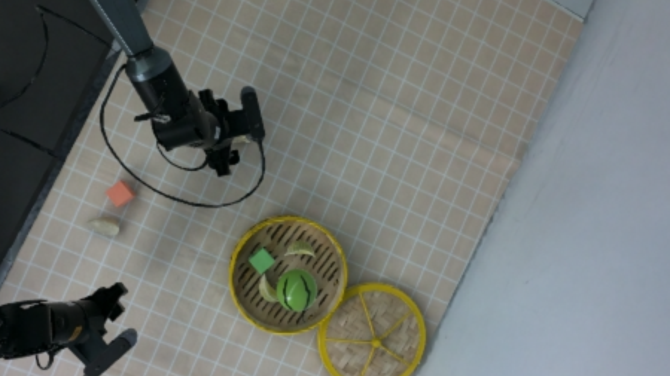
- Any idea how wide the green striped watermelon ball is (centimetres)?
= 7.0
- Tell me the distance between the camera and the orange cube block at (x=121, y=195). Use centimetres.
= 80.7
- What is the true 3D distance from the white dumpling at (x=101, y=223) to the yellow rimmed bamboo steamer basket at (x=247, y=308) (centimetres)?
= 31.1
